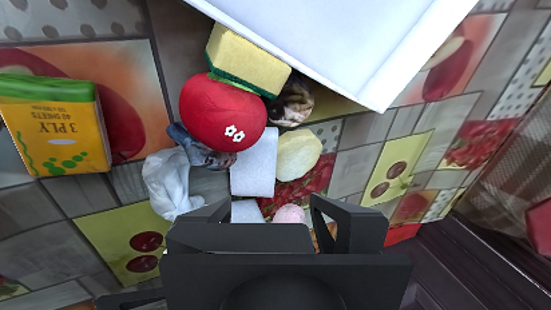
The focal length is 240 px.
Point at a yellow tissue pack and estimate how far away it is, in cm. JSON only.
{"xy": [48, 144], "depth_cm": 17.4}
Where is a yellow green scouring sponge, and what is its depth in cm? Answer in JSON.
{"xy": [224, 58], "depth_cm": 16.2}
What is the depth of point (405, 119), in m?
0.35
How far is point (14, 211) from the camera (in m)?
0.22
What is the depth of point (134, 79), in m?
0.19
